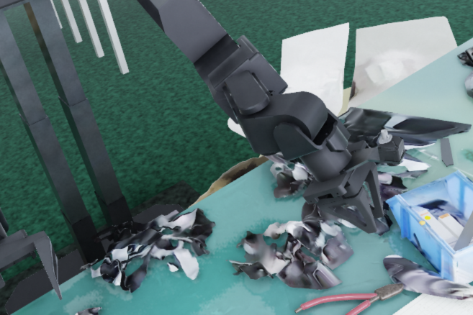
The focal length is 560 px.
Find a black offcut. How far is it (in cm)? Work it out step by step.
Position in the image: (127, 239)
Edge pixels: (94, 241), (162, 230)
Size in the image = √((162 - 94)² + (241 - 230)²) = 69 px
Physical size ≈ 12.2 cm
Distance = focal length × physical size / size in the image = 560 × 12.2 / 69 = 99.0 cm
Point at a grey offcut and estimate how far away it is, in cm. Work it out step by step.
Position in the image: (329, 252)
Edge pixels: (317, 250), (344, 235)
Size in the image = √((344 - 317)² + (250 - 235)²) = 31 px
Physical size ≈ 5.2 cm
Distance = focal length × physical size / size in the image = 560 × 5.2 / 31 = 93.9 cm
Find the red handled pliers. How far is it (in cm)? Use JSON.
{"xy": [394, 289], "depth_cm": 79.3}
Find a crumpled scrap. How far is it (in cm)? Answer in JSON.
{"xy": [140, 249], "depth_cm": 96.9}
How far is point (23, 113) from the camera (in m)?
1.188
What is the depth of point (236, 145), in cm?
252.2
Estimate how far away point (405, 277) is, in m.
0.802
